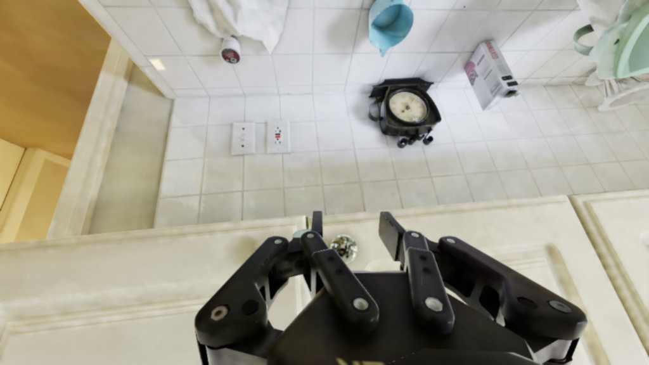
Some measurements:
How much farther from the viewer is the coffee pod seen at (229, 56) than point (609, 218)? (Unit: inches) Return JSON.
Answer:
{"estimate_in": 8.3}
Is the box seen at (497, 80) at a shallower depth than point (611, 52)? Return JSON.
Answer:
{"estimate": false}
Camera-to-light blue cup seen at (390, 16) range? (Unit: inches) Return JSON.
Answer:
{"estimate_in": 19.3}
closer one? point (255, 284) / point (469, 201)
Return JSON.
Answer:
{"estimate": "point (255, 284)"}
